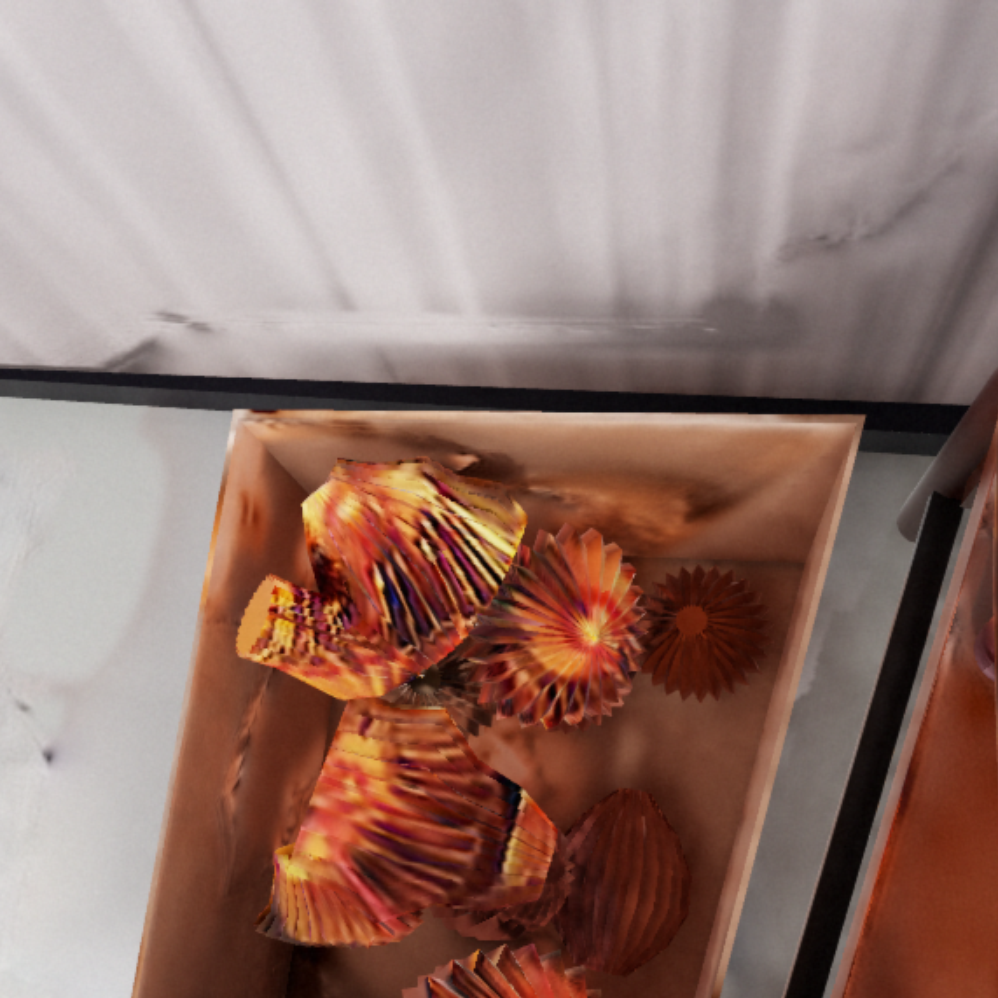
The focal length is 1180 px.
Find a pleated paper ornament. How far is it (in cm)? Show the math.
Position in the image: (374, 554)
Edge pixels: (322, 690), (443, 466)
Apparent span = sqrt((443 - 322)^2 + (690 - 466)^2) = 255 px
Actual span: about 14.7 cm
Distance = focal length * actual span / apparent span = 1180 * 14.7 / 255 = 68.0 cm
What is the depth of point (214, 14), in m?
0.58
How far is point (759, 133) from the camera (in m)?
0.60
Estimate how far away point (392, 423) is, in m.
0.72
